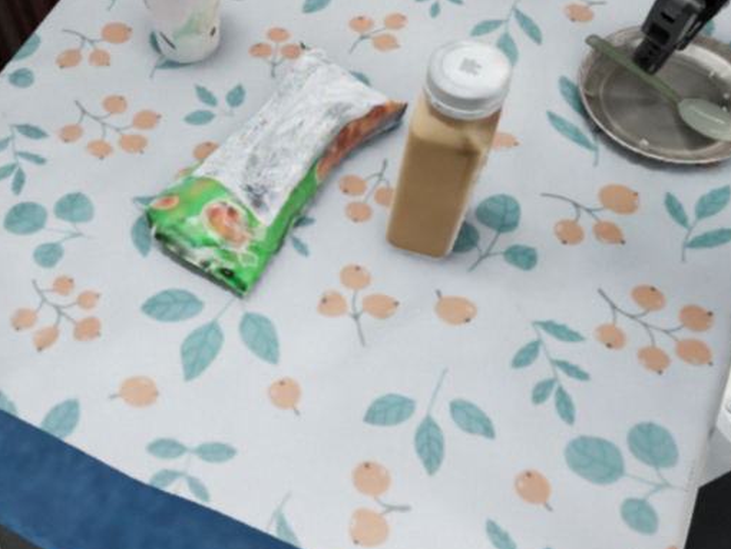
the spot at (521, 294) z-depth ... 0.553 m
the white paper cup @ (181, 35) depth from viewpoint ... 0.605 m
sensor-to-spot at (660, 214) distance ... 0.599 m
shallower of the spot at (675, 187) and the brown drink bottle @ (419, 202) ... the brown drink bottle @ (419, 202)
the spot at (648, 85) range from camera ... 0.660 m
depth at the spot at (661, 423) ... 0.518 m
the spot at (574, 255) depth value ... 0.574 m
